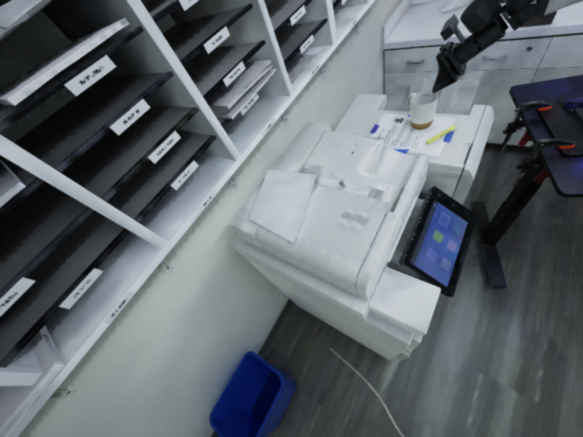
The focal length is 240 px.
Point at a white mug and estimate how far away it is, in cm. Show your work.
Position in the image: (427, 102)
Opposite edges: (423, 91), (423, 129)
Apparent size = 129 - 91 = 38 px
Actual size ≈ 14.1 cm
Depth = focal length × actual size / apparent size = 240 × 14.1 / 38 = 89.1 cm
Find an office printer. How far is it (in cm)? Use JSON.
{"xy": [376, 207], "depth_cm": 65.3}
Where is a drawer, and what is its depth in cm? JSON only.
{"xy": [404, 64], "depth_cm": 173.3}
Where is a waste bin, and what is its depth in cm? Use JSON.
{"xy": [250, 410], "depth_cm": 143.5}
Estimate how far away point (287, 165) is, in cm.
86.7
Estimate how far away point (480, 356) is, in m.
1.271
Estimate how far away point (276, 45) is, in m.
0.538
